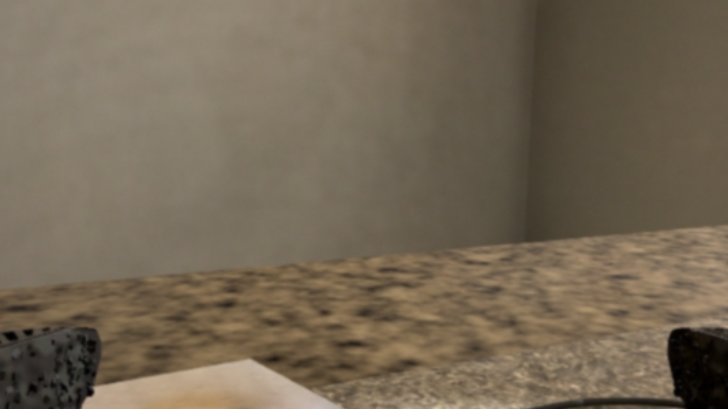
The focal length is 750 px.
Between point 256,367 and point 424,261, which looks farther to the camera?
point 424,261

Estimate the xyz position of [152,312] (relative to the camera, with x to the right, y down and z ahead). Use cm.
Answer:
(-24.3, 12.4, 87.8)

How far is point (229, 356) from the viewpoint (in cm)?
74.2

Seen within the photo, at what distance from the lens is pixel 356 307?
0.914 meters

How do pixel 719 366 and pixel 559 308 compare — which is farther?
pixel 559 308

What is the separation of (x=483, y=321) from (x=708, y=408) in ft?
2.527

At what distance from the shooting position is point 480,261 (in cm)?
117.8

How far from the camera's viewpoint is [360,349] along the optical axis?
767 millimetres

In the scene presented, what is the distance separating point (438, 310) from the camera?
35.78 inches

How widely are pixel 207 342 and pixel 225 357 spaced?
0.049 metres

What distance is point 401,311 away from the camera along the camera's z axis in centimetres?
90.0

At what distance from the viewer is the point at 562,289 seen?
3.329 ft

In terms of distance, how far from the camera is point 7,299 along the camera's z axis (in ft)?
3.024

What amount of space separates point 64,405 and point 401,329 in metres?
0.729

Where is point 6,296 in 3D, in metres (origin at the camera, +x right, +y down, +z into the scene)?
(-0.432, 0.111, 0.933)

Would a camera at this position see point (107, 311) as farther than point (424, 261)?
No

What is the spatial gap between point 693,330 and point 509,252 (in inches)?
45.13
